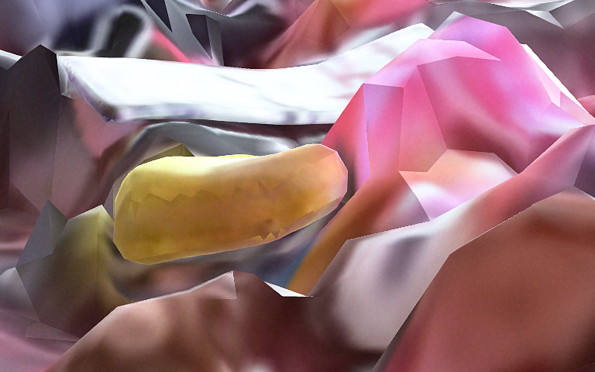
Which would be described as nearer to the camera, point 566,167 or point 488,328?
point 488,328

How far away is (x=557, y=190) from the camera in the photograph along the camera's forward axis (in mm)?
233

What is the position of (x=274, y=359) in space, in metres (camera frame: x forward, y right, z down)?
(0.254, -0.004, 0.034)

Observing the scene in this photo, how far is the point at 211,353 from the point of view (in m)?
0.244

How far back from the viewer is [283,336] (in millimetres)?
257

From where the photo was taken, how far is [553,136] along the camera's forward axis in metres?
0.296

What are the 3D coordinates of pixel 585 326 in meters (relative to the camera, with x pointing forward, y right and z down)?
(0.197, 0.043, 0.021)

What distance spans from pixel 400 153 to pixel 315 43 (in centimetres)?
20.1

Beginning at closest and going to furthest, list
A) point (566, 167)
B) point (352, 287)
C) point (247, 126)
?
point (566, 167) < point (352, 287) < point (247, 126)

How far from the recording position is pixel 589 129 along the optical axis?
243 millimetres

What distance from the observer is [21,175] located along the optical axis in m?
0.408

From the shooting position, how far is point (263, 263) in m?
0.309

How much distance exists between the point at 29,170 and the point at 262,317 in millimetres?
167

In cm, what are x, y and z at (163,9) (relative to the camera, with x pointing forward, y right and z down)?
(49.3, -5.1, -6.7)

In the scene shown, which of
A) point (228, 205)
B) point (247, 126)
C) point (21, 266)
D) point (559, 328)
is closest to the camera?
point (559, 328)

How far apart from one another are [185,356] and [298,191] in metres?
0.059

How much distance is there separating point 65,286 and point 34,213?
0.095 m

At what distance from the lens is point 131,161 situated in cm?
36.1

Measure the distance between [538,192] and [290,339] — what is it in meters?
0.057

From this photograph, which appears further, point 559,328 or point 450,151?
point 450,151

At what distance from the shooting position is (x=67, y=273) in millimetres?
309

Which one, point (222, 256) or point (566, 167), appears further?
point (222, 256)

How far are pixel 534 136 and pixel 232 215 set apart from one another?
72 mm
